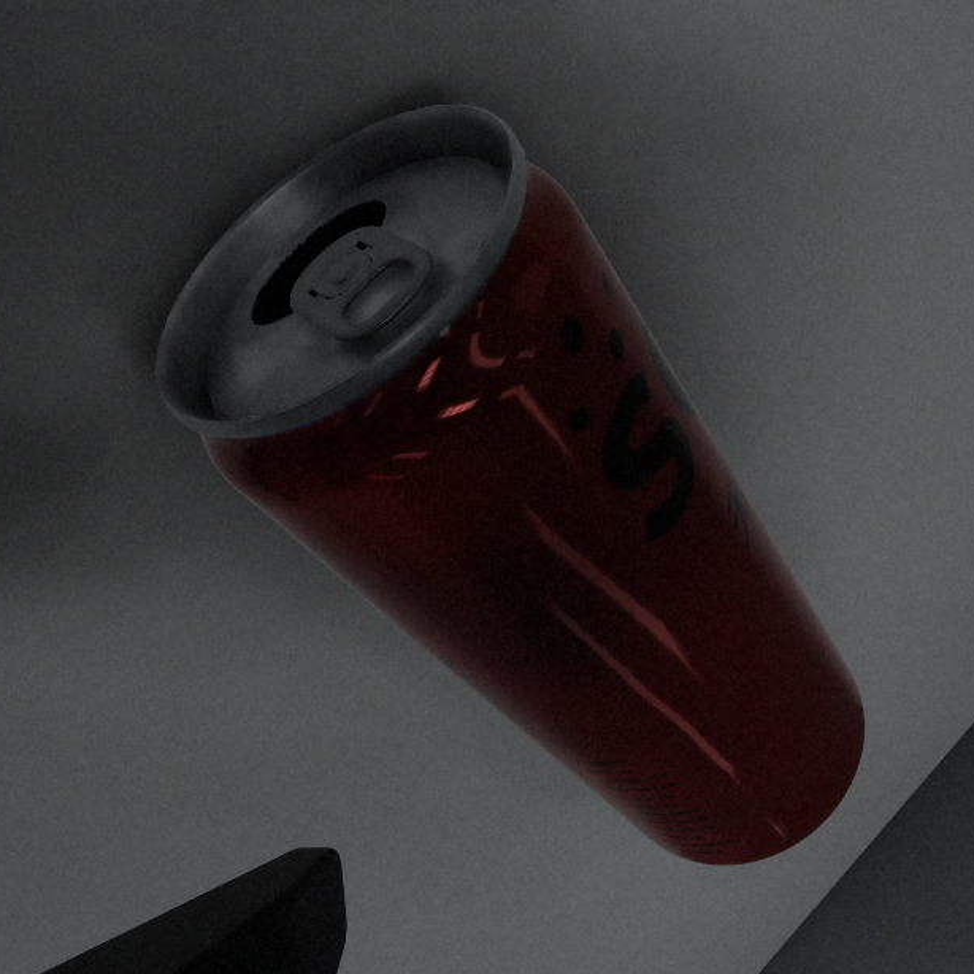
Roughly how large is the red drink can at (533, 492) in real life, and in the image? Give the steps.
Real span ≈ 14.5 cm
Edge pixels: (269, 190), (822, 823)
Span in pixels = sqrt((822 - 269)^2 + (823 - 190)^2) = 841 px
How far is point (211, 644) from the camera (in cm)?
19.8
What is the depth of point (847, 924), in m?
0.371
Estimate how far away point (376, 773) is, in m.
0.240
